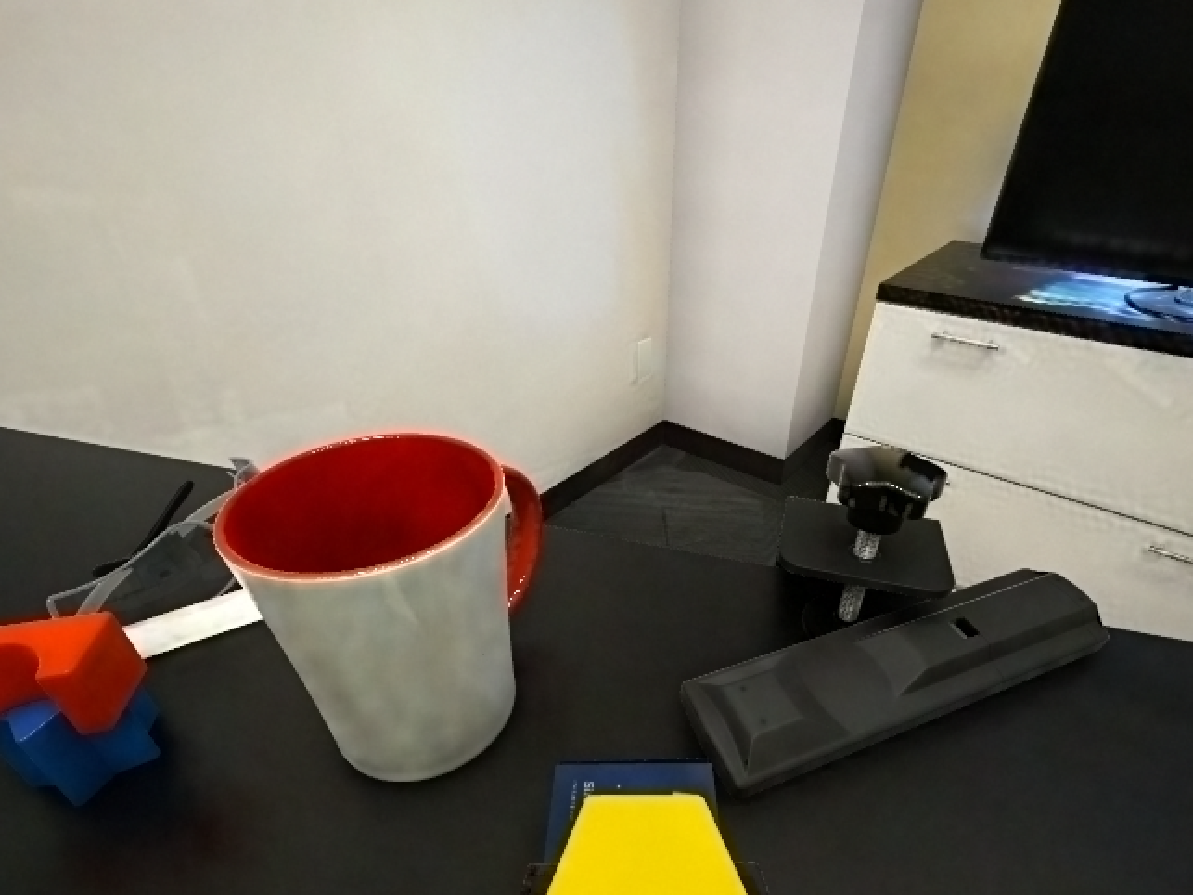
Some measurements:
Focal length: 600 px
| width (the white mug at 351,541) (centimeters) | 12.2 |
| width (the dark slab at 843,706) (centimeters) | 5.0 |
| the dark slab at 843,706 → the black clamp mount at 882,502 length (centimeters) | 8.4 |
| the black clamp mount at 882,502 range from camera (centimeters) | 24.2 |
